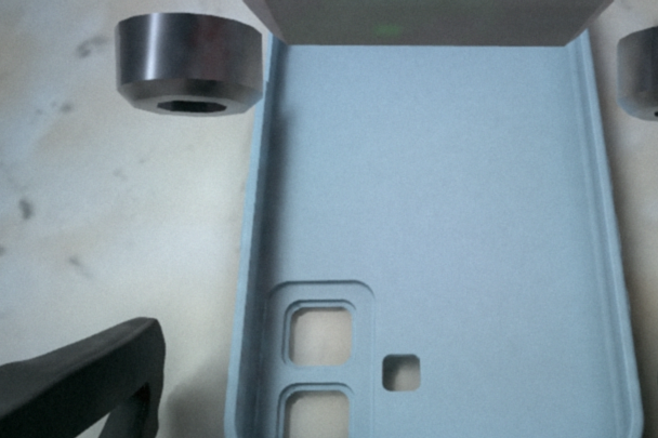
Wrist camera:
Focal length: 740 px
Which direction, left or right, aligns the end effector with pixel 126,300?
Left
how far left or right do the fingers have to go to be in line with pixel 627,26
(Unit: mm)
53 millimeters to the right
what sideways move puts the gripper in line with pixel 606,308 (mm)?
38 millimeters to the right
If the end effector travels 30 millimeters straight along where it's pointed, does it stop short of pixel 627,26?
Yes
